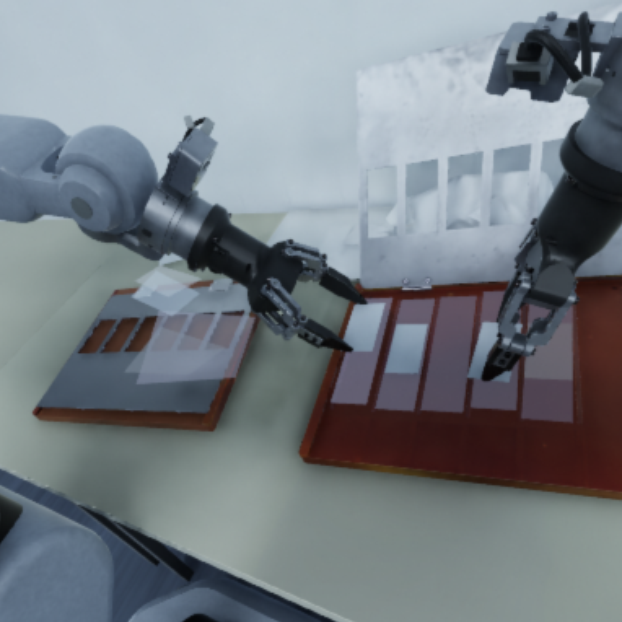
When you look at this photo, can you tell me which of the two, the slotted board at (616, 332) or the spot at pixel (103, 108), is positioned farther away from the camera that took it?
The spot at pixel (103, 108).
is the translucent film sheet at (207, 341) nearer to camera compared to the white strip at (402, 362)
(Y/N)
N.
Distance of the white strip at (402, 362) relative to the translucent film sheet at (207, 341)? Roughly is fine.
27 cm.
